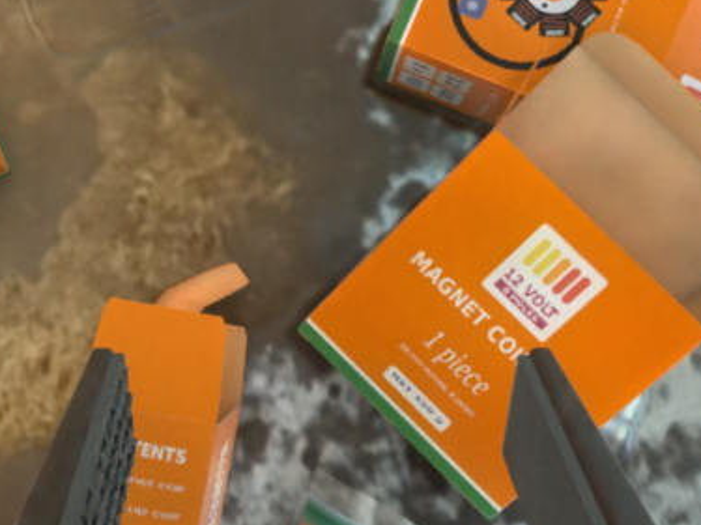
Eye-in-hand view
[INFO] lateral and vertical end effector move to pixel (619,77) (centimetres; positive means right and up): 12, 1
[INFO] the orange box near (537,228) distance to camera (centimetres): 29
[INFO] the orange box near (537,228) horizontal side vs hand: right
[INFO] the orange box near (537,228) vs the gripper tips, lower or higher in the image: higher
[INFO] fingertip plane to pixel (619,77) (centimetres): 18
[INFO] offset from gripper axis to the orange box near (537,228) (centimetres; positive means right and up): 8, -3
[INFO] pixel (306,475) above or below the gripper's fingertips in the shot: below
